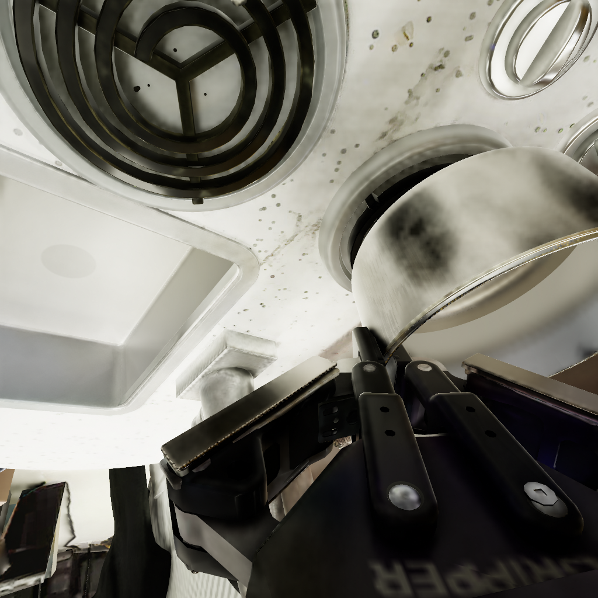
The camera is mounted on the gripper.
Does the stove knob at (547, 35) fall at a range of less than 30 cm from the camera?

Yes.

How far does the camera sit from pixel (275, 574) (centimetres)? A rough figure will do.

6 cm.

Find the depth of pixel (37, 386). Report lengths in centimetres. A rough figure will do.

33 cm.

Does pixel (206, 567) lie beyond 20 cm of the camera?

No.

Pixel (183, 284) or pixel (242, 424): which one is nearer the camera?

Pixel (242, 424).

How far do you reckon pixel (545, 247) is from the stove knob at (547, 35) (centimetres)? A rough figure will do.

12 cm.

